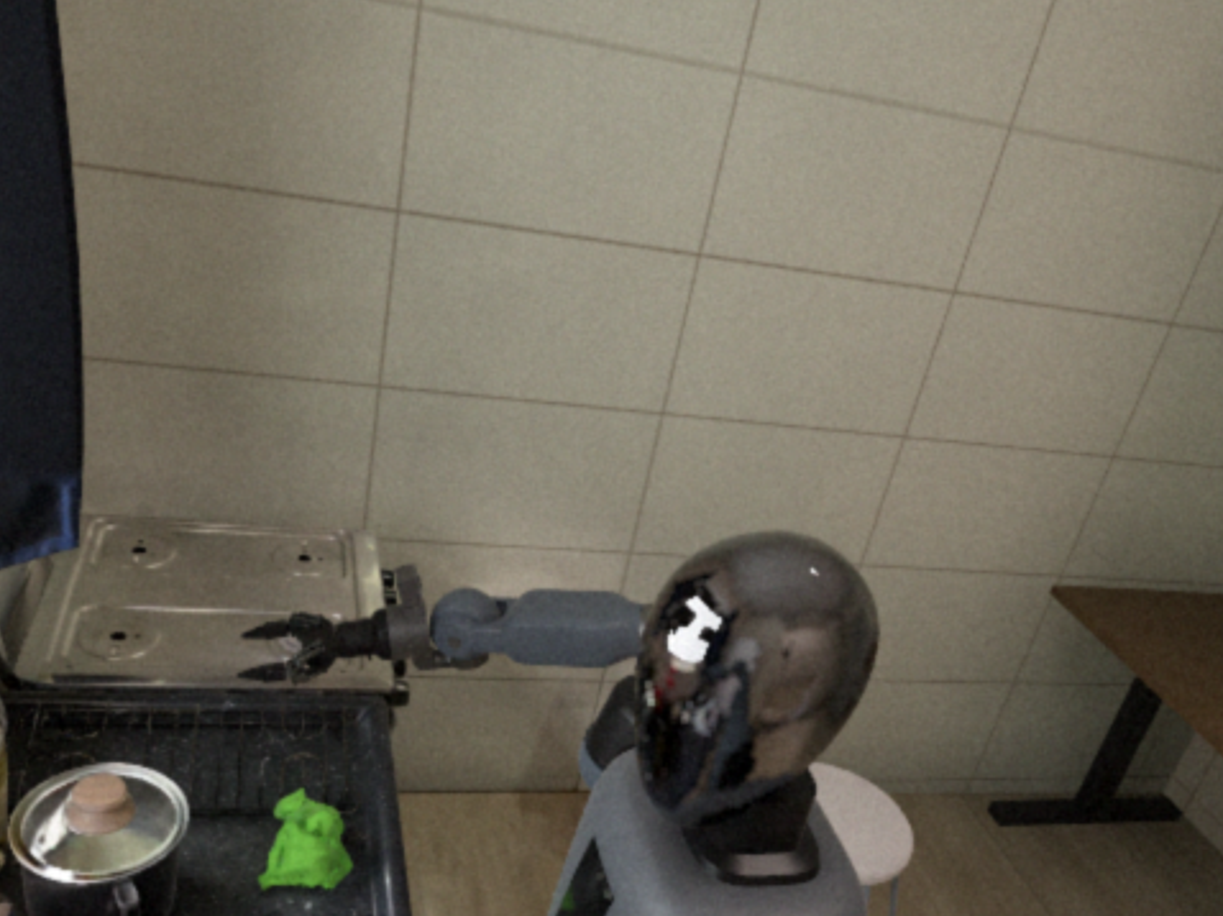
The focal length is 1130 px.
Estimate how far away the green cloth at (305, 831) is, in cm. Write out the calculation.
True size ≈ 10.6 cm
Opposite edges: (305, 798), (305, 887)
Size in pixels = 887 - 798 = 89 px
Depth = focal length × true size / size in pixels = 1130 × 10.6 / 89 = 134.6 cm
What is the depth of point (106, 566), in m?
1.83
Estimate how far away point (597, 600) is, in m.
1.48
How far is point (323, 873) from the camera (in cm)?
134.5
